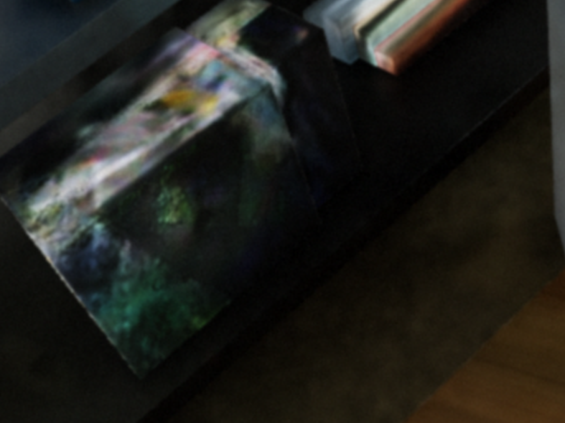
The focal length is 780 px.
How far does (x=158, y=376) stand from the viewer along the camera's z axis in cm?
45.0

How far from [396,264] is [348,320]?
0.177ft

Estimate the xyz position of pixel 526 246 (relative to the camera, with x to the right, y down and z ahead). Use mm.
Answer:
(158, 21, 558)

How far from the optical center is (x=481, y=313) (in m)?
0.535

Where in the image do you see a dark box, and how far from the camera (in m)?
(167, 145), 0.387 m

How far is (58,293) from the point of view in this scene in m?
0.504

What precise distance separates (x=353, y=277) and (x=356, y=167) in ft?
0.334

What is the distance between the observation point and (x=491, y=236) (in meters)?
0.568

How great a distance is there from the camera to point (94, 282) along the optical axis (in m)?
0.386

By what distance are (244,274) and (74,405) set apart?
12.4 centimetres

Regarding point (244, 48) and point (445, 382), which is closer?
point (244, 48)

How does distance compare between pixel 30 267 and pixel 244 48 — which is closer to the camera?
pixel 244 48

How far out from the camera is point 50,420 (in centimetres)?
44.7

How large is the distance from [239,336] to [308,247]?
0.068m

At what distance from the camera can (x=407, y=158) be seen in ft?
1.662

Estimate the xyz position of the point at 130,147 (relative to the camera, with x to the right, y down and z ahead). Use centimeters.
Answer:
(-7.8, -3.3, 39.3)

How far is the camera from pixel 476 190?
0.594 meters
